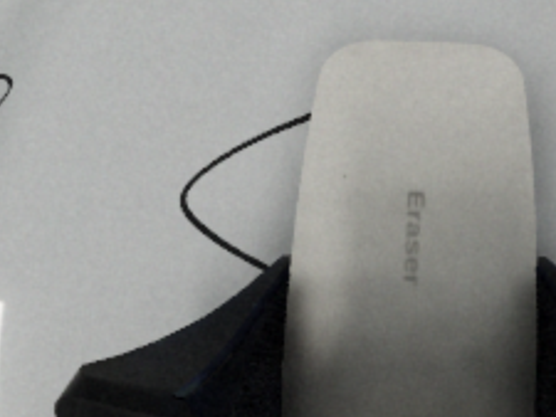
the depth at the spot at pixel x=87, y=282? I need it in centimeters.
16.5 centimeters or so.
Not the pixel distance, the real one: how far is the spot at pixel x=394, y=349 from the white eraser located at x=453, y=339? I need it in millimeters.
The distance is about 14 millimeters.
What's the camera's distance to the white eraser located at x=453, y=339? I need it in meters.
Around 0.095 meters.
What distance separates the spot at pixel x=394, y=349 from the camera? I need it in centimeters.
9.8 centimeters.
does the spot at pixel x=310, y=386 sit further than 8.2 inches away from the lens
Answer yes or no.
no
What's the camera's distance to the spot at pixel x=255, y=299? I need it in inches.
3.9 inches from the camera.
